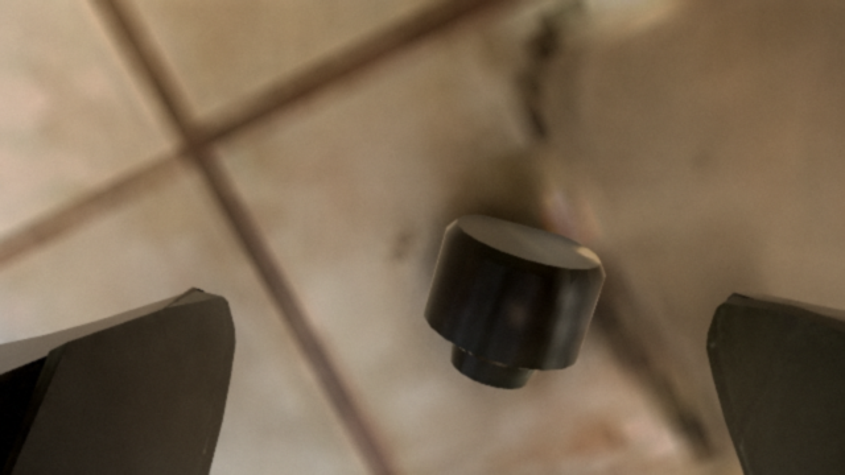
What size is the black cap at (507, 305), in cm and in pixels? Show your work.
Physical size ~ 3.0 cm
Endpoints: (430, 284), (588, 327)
Apparent size = sqrt((588 - 430)**2 + (327 - 284)**2) = 164 px
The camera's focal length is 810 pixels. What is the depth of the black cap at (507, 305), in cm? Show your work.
Distance from the camera = focal length * physical size / apparent size = 810 * 3.0 / 164 = 14.8 cm
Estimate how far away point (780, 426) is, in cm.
10.2
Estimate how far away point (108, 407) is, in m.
0.080
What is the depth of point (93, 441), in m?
0.076
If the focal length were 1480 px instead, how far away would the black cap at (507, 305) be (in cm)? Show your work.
Distance from the camera = focal length * physical size / apparent size = 1480 * 3.0 / 164 = 27.1 cm
